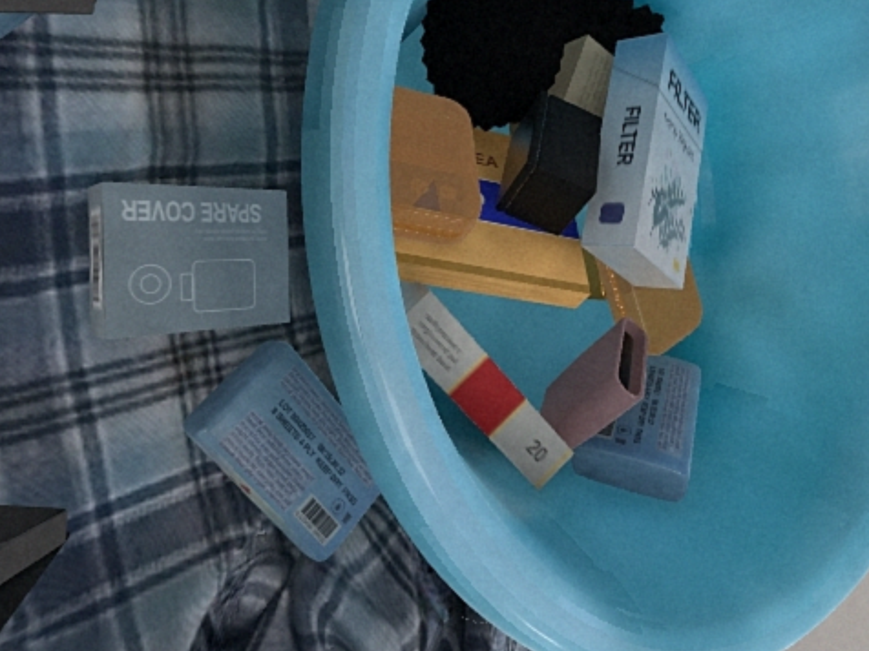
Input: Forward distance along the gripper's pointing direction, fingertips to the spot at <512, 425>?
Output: Estimated 3.7 inches.
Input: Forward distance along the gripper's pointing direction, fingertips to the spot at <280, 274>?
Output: Estimated 3.2 inches.
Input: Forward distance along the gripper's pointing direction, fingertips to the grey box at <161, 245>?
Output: Estimated 2.1 inches.
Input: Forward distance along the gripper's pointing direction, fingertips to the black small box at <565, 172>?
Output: Estimated 3.4 inches.
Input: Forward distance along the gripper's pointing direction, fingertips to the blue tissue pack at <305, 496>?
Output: Estimated 3.5 inches.
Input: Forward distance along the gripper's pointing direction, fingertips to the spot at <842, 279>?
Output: Estimated 7.0 inches.
